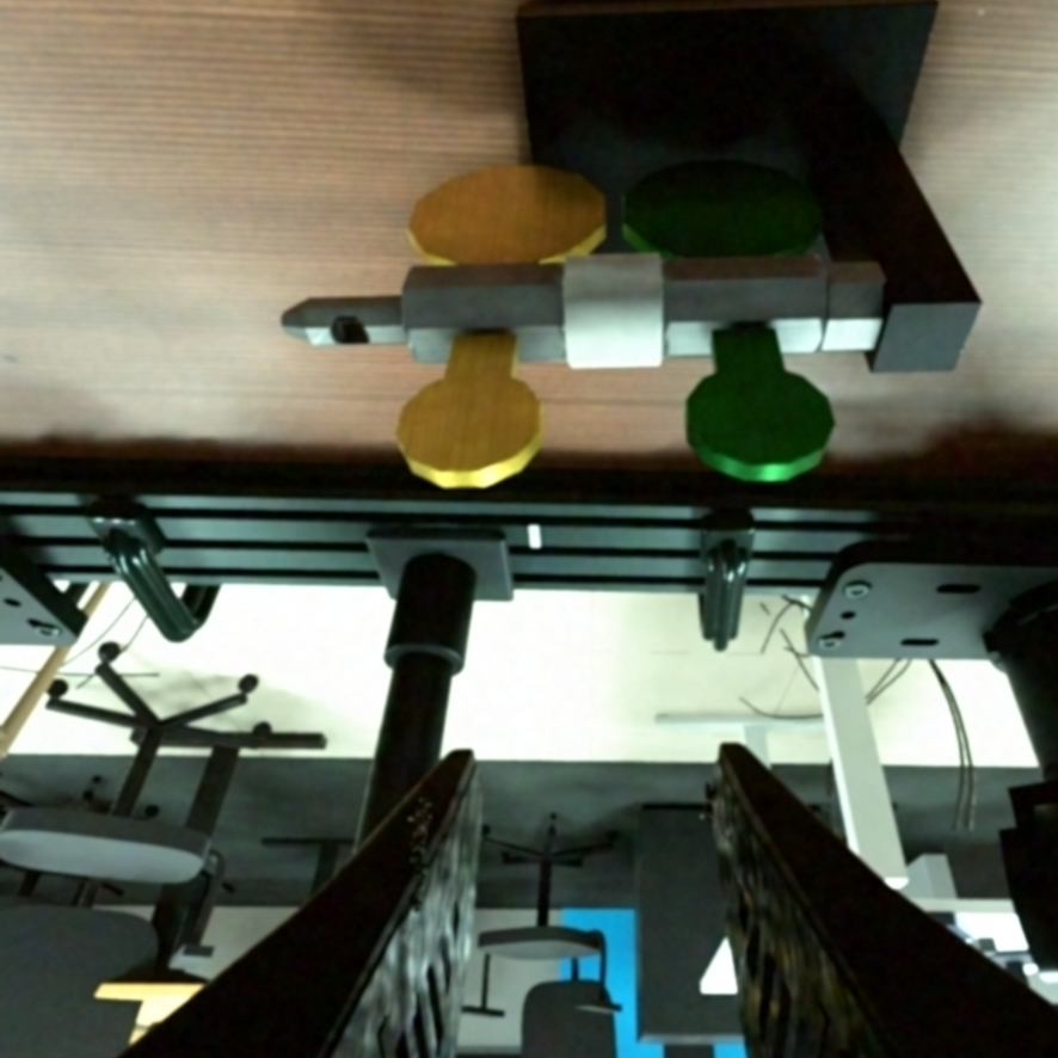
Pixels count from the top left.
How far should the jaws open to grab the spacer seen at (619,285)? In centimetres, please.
1.8 cm
